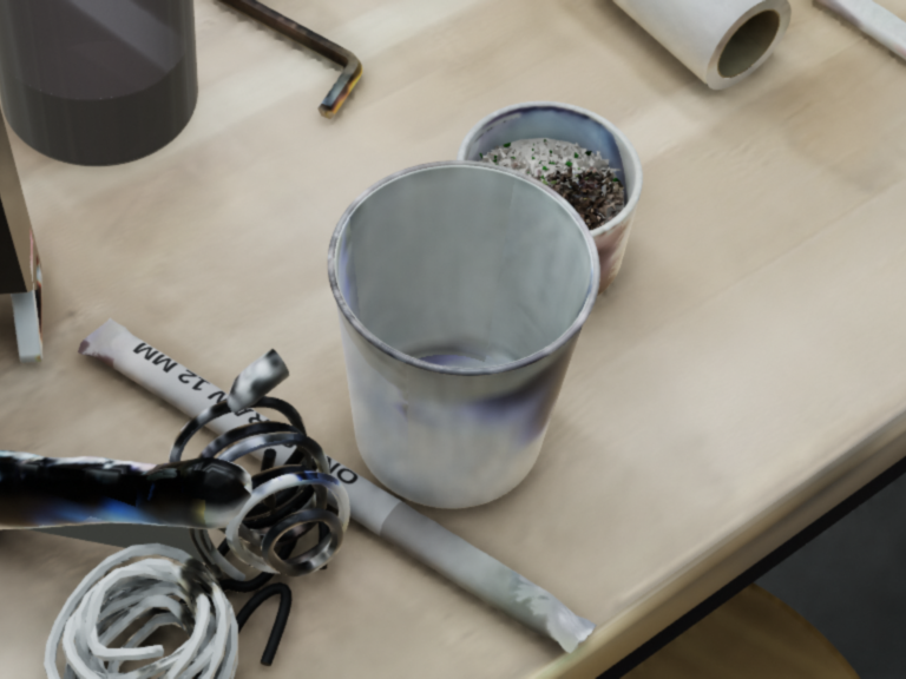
Width of the tall cup please. Answer in inches. Number only.

3.7

The tall cup — real length? Answer in inches. Number only.

5.4

Where along the depth axis is the wrapped stick at pixel (x=516, y=600), counting from the camera? Answer in inches. Number only.

26.9

